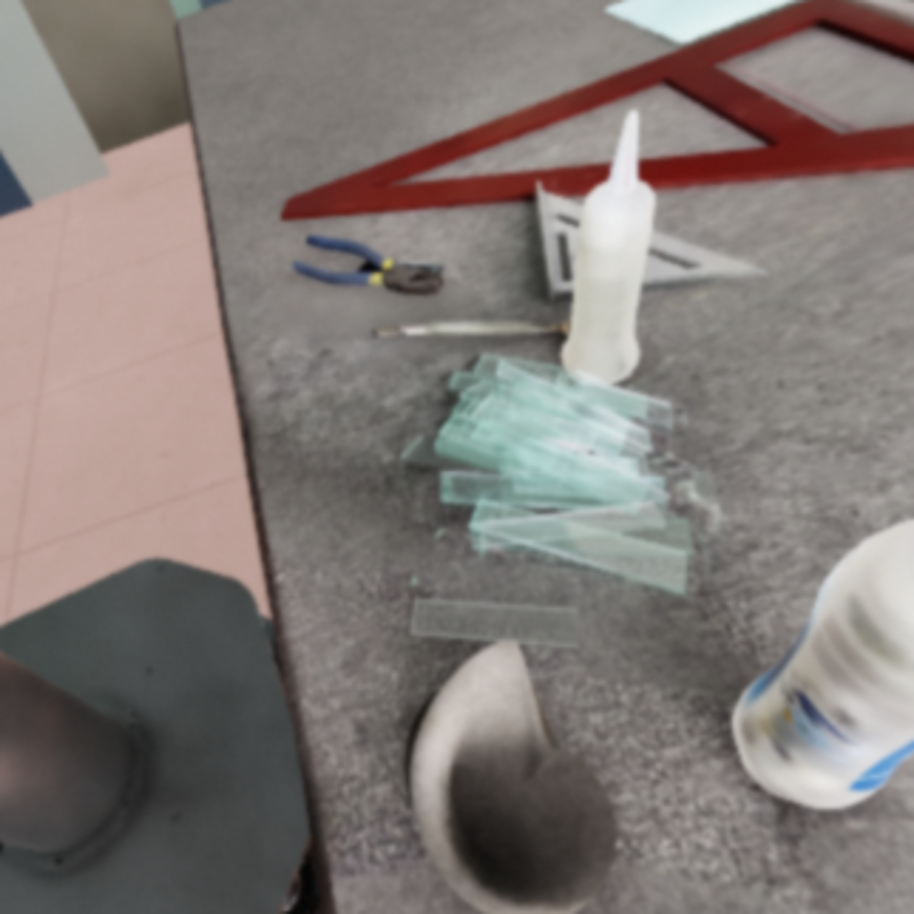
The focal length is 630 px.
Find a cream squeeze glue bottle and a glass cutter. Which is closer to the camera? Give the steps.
Cream squeeze glue bottle: at (625, 251), depth ≈ 41.1 cm
Glass cutter: at (506, 327), depth ≈ 55.5 cm
Comparison: 41.1 < 55.5
Closer: cream squeeze glue bottle
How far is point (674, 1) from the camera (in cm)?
89.2
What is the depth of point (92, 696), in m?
0.833
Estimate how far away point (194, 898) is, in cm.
66.0
